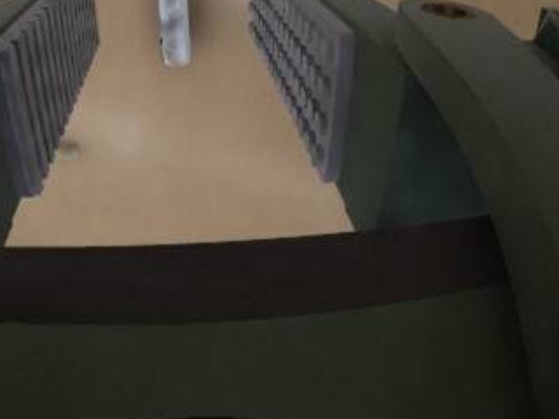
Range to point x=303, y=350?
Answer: 0.019 m
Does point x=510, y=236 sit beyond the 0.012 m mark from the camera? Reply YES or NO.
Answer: YES
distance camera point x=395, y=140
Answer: 0.048 m
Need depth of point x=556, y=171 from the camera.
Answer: 0.022 m
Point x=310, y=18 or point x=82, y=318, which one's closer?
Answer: point x=82, y=318
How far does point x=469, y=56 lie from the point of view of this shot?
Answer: 0.034 m
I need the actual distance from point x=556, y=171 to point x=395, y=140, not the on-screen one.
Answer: 0.027 m
